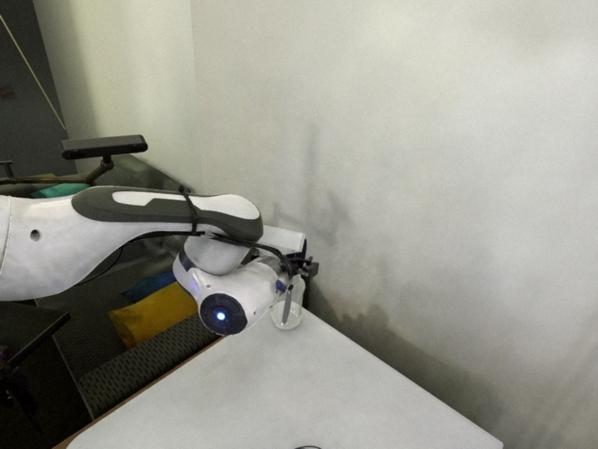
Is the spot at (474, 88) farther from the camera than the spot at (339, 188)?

No

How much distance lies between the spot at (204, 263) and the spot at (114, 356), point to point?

30 inches

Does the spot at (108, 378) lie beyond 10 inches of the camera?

Yes

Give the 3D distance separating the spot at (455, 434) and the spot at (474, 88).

28 inches

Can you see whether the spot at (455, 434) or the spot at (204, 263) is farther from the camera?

The spot at (455, 434)

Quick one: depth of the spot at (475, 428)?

25 inches

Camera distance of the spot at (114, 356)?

38 inches

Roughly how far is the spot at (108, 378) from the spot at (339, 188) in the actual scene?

31 inches

